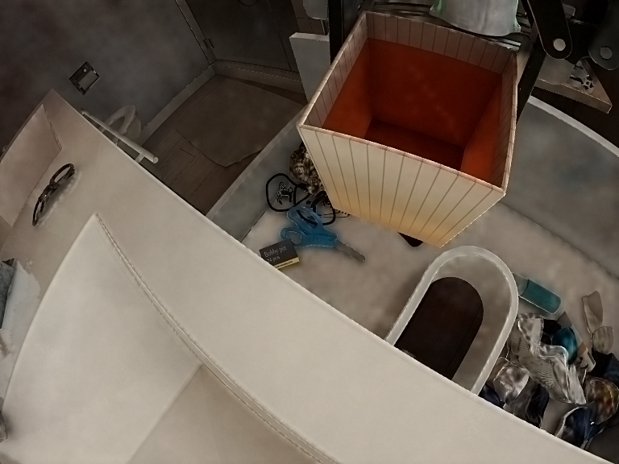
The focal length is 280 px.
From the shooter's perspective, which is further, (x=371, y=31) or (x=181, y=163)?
(x=181, y=163)

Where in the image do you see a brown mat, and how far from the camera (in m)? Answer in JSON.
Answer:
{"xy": [221, 116], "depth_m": 1.592}

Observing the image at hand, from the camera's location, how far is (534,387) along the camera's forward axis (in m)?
0.23

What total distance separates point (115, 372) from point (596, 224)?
23.16 inches

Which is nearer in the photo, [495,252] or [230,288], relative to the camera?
[230,288]

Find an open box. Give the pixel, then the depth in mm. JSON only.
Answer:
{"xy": [392, 113], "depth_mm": 164}

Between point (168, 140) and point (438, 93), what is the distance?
1.89 m

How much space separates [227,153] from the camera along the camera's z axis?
141.9 cm

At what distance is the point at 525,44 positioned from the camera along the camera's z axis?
0.221 ft

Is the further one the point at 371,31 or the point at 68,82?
the point at 68,82

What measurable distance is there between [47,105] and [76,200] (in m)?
0.58

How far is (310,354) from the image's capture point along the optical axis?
0.331ft

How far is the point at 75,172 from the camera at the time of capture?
0.21 m

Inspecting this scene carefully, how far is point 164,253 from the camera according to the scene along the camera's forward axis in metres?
0.14

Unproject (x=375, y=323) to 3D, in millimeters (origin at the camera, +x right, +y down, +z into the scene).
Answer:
(85, 117, 340)

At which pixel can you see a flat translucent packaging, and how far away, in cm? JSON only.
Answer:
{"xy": [591, 303], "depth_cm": 26.4}

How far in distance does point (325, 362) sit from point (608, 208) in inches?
15.86

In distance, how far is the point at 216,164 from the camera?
1418 millimetres

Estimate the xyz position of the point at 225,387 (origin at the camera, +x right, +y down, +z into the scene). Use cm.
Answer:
(-7.6, 14.0, 21.9)

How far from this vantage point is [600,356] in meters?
0.22
